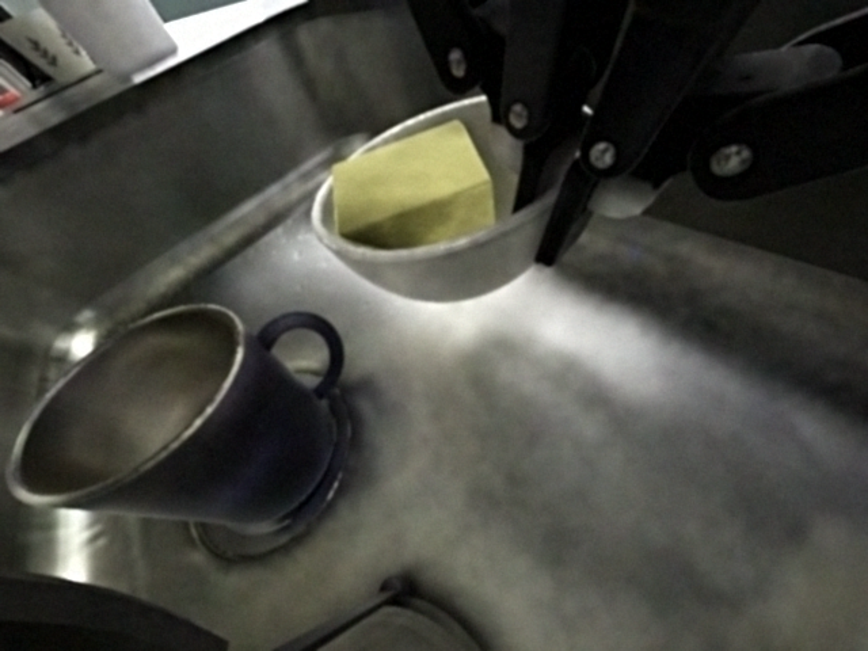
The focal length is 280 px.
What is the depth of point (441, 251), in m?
0.08
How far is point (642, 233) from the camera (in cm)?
18.1
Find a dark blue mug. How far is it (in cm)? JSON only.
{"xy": [221, 427], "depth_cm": 11.0}
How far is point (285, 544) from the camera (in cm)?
16.0
